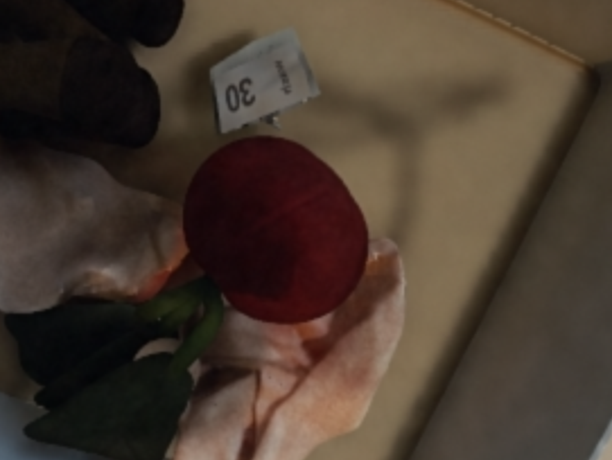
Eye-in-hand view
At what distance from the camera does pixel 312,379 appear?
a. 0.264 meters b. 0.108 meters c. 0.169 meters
a
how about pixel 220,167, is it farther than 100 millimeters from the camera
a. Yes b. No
a
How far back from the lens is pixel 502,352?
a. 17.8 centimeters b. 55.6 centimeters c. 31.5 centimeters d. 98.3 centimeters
c
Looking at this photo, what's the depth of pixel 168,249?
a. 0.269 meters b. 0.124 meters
a
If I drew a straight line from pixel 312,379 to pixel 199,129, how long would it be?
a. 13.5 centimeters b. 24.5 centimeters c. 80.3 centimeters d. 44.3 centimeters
a
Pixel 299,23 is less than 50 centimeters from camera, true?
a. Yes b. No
a
